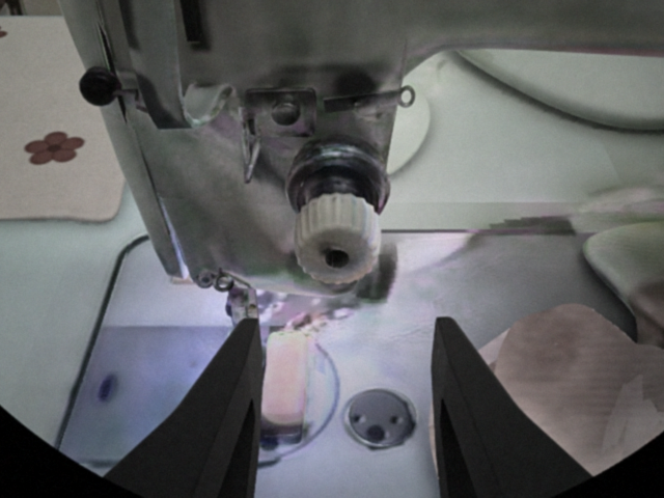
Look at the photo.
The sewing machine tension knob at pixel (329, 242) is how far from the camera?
153 millimetres

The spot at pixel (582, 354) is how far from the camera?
267 millimetres

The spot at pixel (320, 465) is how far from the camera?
255 millimetres

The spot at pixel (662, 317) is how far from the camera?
283 millimetres

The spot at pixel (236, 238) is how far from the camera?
211 millimetres

